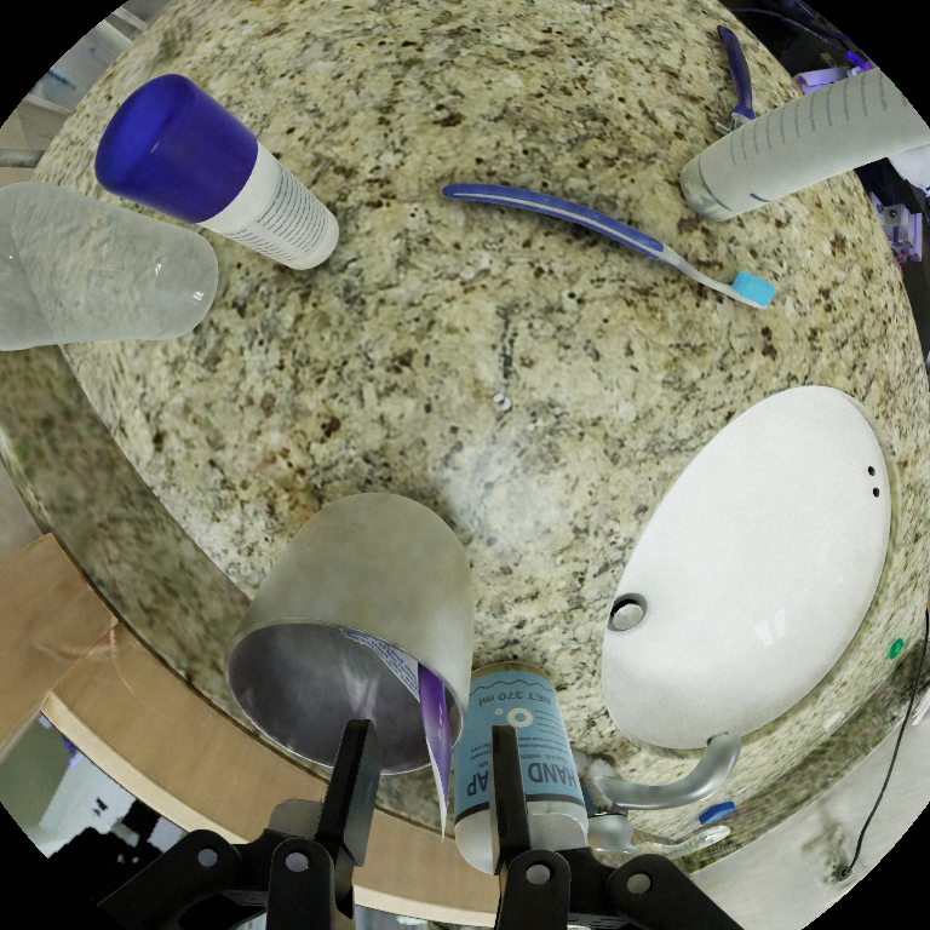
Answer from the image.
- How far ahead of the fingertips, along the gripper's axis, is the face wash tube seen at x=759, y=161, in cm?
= 5.3
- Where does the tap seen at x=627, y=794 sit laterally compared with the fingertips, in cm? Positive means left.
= -13.7
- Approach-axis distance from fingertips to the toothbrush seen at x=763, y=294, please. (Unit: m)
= 0.105
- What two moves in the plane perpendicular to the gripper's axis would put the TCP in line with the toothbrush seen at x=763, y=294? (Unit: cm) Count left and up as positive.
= -16.8, 14.5
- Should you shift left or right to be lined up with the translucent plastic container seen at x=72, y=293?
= left
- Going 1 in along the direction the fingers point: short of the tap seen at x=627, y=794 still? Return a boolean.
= true
